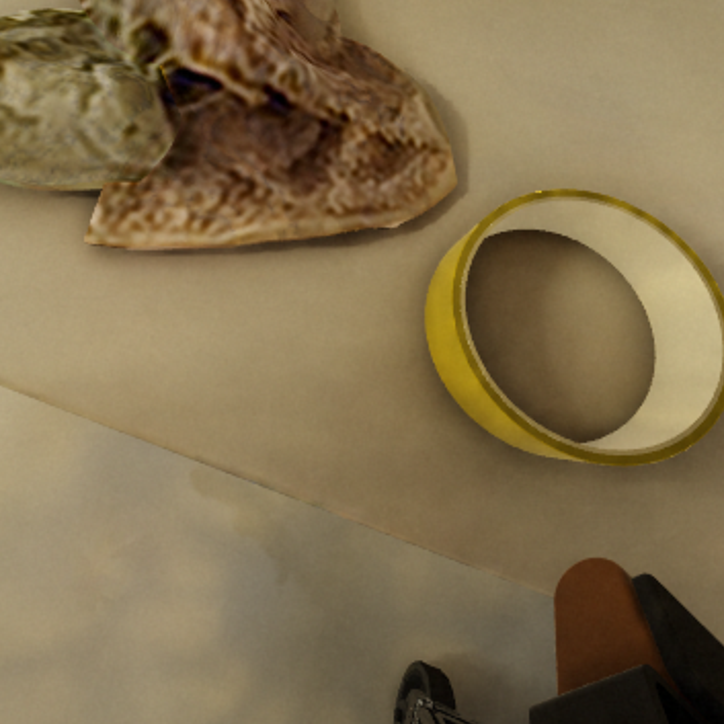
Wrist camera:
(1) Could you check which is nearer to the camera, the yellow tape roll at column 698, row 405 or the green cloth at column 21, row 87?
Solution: green cloth
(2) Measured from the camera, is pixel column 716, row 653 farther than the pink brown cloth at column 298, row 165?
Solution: no
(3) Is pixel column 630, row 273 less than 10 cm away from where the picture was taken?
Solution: no
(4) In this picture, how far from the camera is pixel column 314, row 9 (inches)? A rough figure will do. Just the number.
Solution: 6
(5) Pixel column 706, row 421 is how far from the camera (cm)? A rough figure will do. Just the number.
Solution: 16
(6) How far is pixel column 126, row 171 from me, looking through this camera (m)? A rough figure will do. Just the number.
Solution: 0.13
